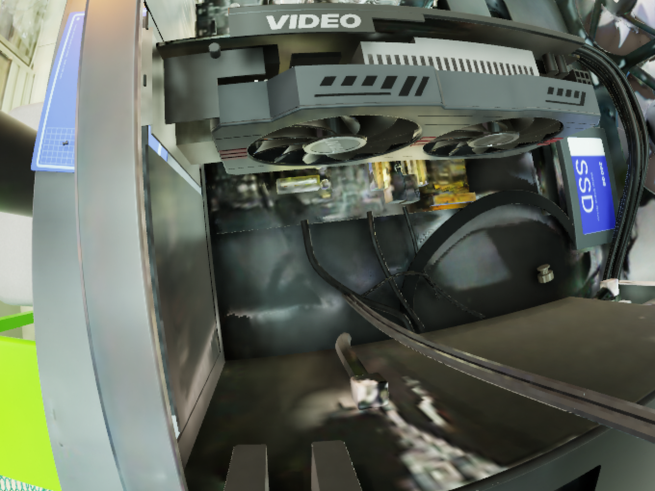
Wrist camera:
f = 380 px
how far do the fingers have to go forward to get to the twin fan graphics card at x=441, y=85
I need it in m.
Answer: 0.048
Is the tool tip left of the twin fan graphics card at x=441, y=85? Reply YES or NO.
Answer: YES
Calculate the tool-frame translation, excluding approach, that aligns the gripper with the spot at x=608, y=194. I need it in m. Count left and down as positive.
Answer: -0.278, -0.076
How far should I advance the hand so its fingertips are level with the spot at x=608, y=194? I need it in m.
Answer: 0.154
